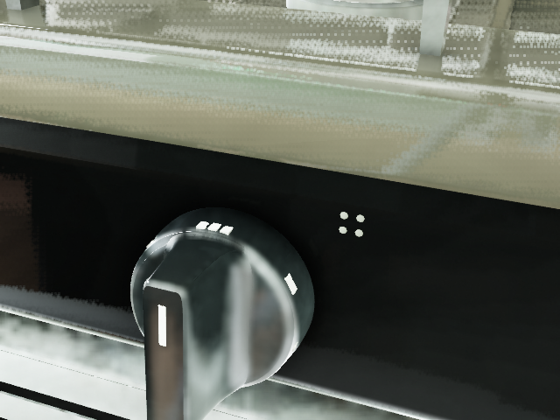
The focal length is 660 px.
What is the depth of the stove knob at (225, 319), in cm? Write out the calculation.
True span ≈ 5.2 cm
Edge pixels: (210, 207), (235, 391)
Apparent span = sqrt((235 - 210)^2 + (391 - 207)^2) = 186 px
Distance = focal length * true span / apparent span = 660 * 5.2 / 186 = 18.5 cm
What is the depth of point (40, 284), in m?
0.22
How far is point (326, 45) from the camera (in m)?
0.16
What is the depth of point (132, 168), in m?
0.19
